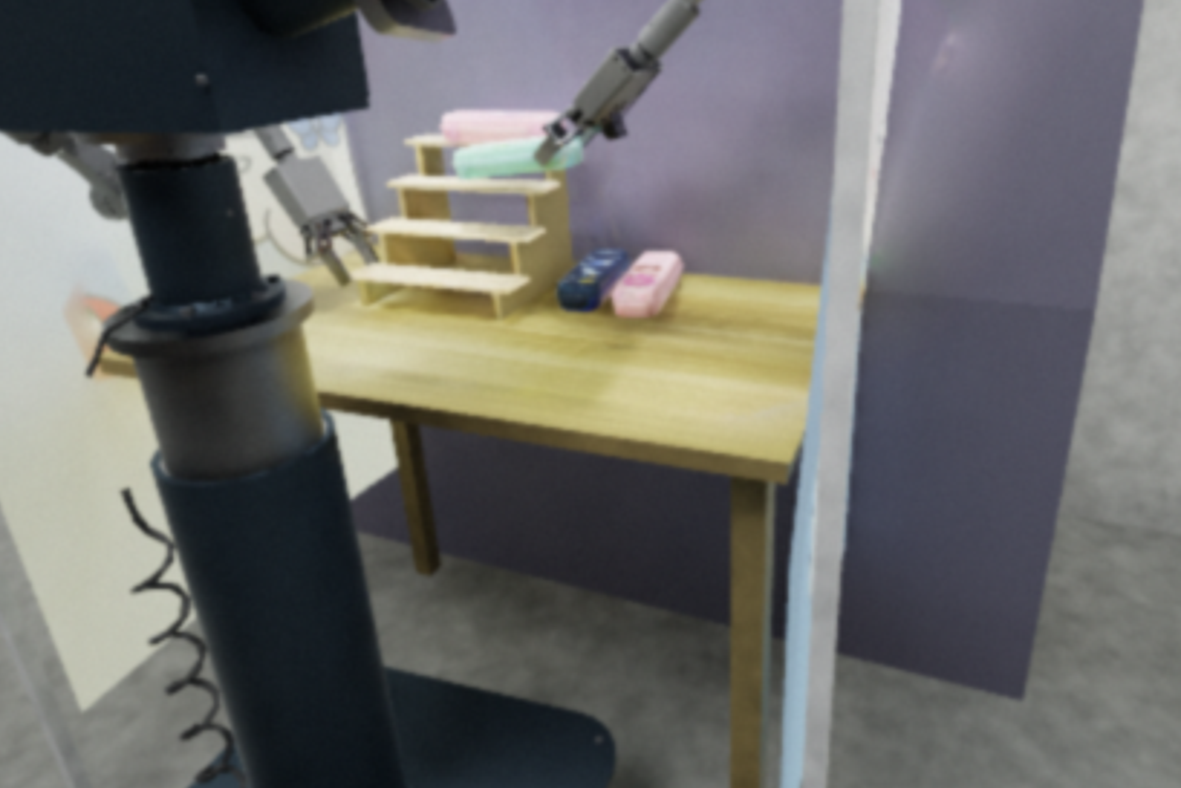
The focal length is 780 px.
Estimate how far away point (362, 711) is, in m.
0.80
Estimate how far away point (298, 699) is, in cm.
74.8
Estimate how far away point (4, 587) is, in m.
1.06
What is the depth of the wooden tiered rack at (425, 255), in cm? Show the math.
True size ≈ 30.3 cm
Edge pixels: (389, 219), (571, 239)
Size in pixels = √((571 − 389)² + (239 − 219)²) = 183 px
Depth = focal length × true size ÷ size in pixels = 780 × 30.3 ÷ 183 = 129.1 cm
